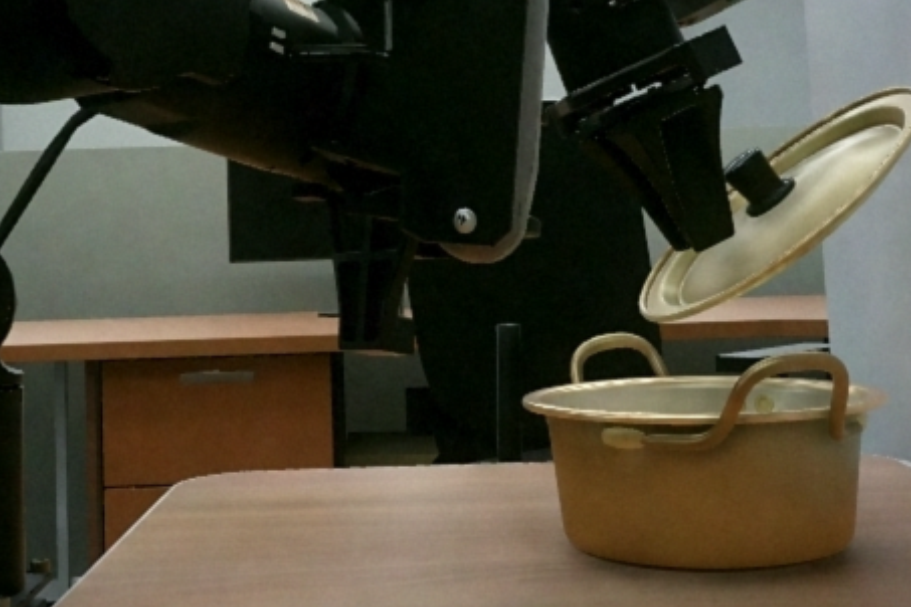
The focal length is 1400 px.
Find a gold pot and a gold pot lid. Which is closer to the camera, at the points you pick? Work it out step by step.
Gold pot: at (656, 479), depth ≈ 59.5 cm
Gold pot lid: at (805, 175), depth ≈ 67.3 cm
Comparison: 59.5 < 67.3
Closer: gold pot
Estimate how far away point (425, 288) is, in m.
2.476
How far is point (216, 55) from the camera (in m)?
0.405
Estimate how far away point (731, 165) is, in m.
0.679
